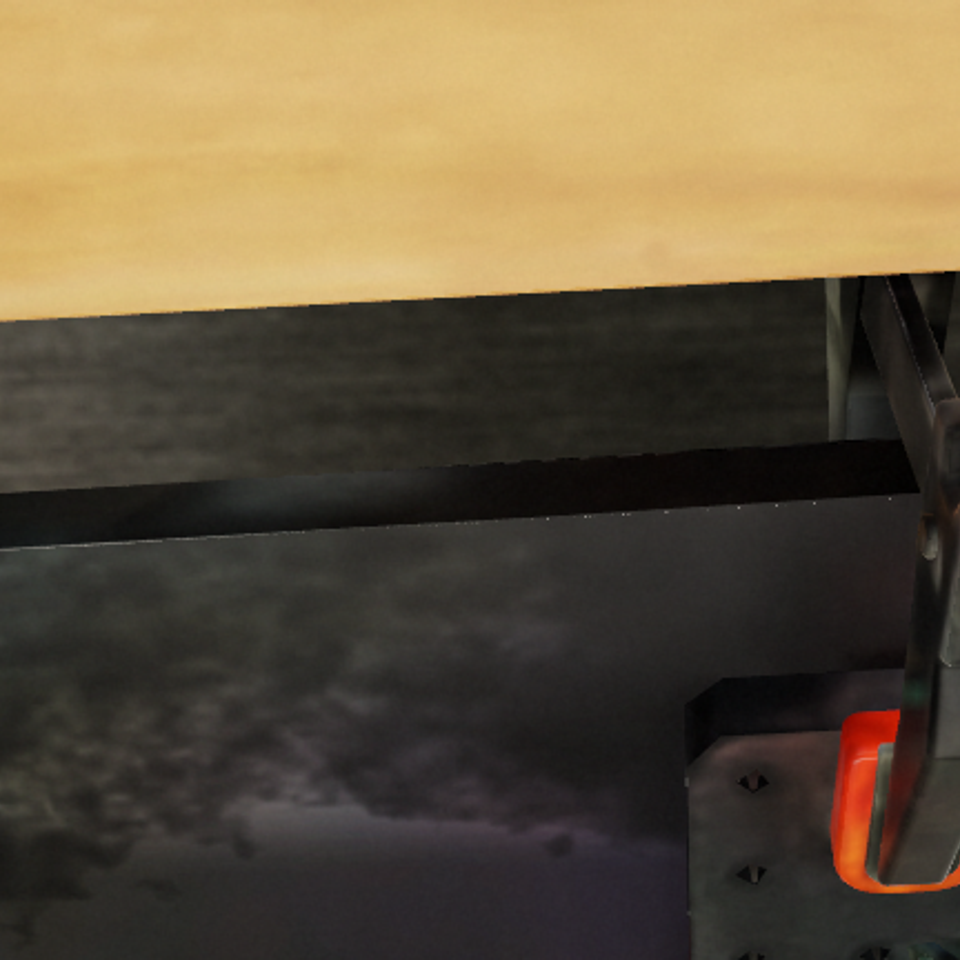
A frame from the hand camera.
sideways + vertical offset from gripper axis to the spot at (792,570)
Right: 2.5 inches; down: 4.7 inches.

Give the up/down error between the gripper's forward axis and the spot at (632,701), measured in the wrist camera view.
Down: 6.0 inches.

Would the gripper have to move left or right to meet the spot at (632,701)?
Right.

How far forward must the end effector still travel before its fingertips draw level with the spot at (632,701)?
About 7.5 inches.

